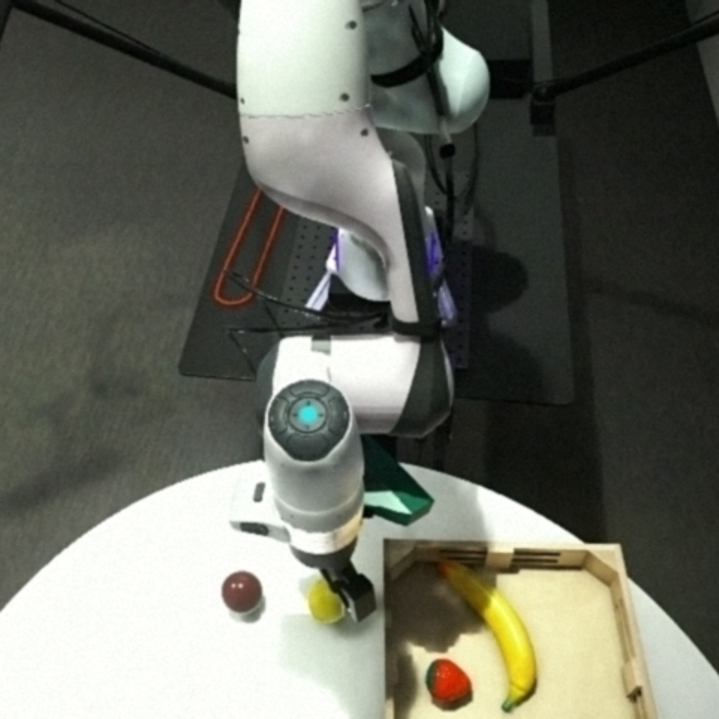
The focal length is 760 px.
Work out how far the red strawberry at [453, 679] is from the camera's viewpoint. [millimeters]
850 mm.
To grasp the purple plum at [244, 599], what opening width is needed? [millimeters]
52 mm.
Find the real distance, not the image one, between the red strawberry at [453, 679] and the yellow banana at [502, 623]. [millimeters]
91 mm.
